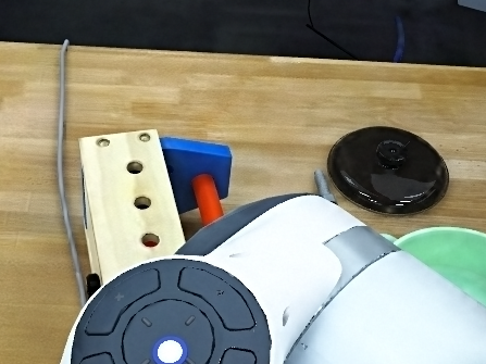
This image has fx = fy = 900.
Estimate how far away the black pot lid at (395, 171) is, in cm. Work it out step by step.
True span ≈ 12.1 cm
Edges: (327, 171), (447, 171)
Span in the image = 447 - 327 = 120 px
Depth = focal length * true span / span in the image = 900 * 12.1 / 120 = 90.8 cm
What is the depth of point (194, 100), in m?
1.009
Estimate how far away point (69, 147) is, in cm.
95.9
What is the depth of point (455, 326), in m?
0.341
